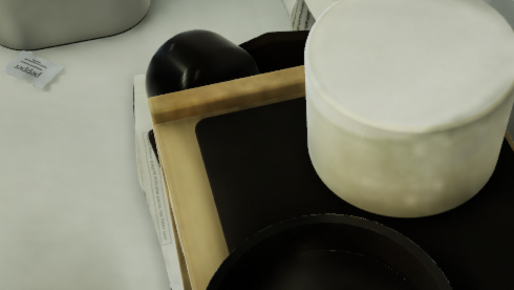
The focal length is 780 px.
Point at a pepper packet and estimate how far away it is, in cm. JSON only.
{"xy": [38, 76], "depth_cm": 54.8}
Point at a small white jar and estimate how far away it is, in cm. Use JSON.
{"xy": [434, 62], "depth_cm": 22.3}
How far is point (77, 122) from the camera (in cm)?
52.5
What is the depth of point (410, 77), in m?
0.220
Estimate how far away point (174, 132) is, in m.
0.267
